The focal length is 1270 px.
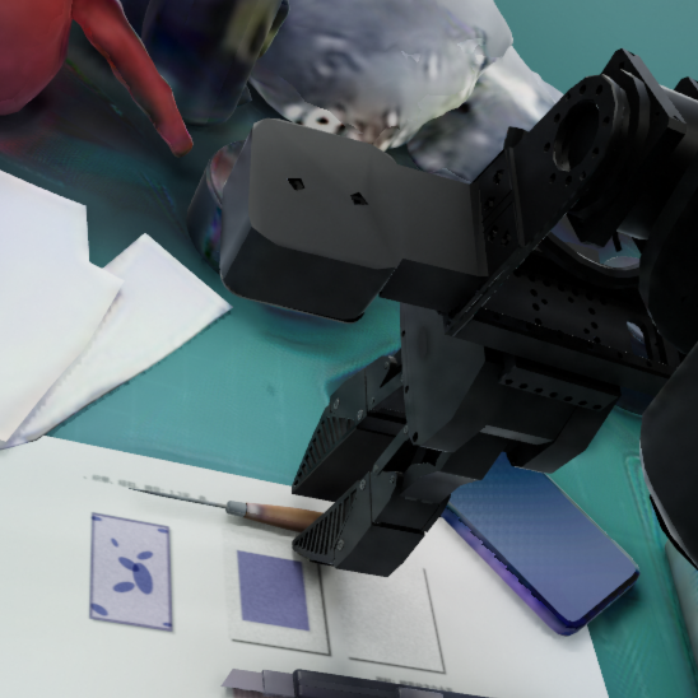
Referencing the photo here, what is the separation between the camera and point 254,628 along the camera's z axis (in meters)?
0.526

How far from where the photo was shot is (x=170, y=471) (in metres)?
0.570

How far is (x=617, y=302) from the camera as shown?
44.4 centimetres

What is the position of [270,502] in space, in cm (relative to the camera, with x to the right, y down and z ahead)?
(-3.6, 7.1, 58.3)

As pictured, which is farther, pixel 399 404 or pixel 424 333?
pixel 399 404

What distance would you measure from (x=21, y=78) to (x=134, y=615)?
0.318 m

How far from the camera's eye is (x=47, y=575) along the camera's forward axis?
0.501m

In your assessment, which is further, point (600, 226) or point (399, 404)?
point (399, 404)

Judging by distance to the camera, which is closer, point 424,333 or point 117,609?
point 424,333

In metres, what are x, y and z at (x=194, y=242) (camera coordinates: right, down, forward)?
(-0.085, -0.058, 0.700)

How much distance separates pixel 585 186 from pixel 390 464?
179 millimetres

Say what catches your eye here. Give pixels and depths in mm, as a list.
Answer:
- black utility knife (321, 692): 506 mm

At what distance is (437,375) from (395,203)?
0.081m

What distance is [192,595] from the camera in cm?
52.5

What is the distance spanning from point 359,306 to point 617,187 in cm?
8.3

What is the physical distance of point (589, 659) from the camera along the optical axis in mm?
599

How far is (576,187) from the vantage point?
1.151 ft

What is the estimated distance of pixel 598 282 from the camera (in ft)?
1.333
